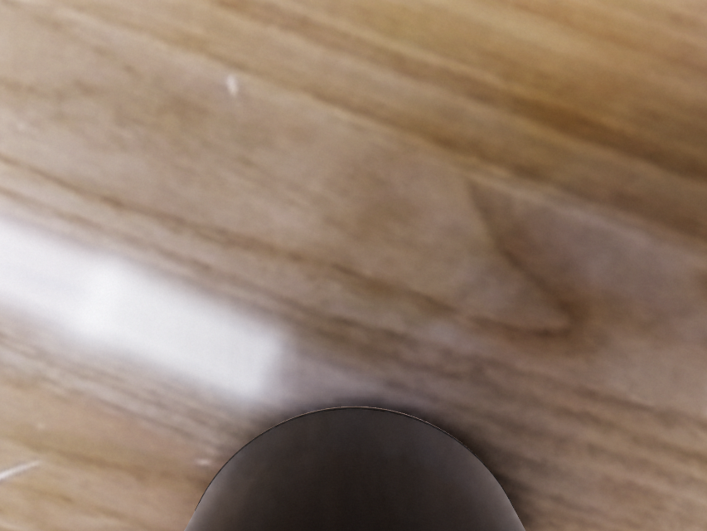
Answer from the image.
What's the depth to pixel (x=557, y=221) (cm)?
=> about 16.6 centimeters
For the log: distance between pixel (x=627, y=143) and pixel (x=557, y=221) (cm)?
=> about 2.3 centimeters
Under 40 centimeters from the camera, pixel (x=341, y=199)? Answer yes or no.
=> yes
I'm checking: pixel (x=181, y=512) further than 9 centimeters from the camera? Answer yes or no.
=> yes
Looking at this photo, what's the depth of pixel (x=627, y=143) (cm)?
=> about 16.4 centimeters
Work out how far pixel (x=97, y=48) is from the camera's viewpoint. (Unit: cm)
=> about 16.3 centimeters
